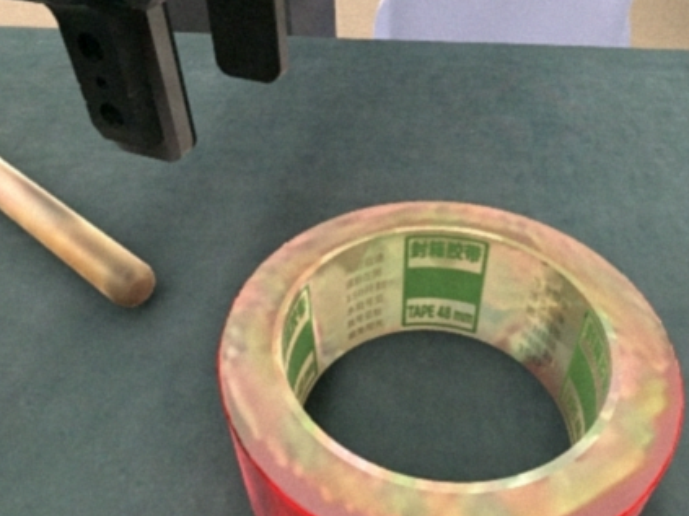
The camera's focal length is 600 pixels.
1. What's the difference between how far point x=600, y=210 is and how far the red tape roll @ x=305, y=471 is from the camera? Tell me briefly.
12.5 cm.
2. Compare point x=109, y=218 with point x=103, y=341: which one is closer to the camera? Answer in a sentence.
It's point x=103, y=341.
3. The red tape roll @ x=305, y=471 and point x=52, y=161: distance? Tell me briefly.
Roughly 22.8 cm.
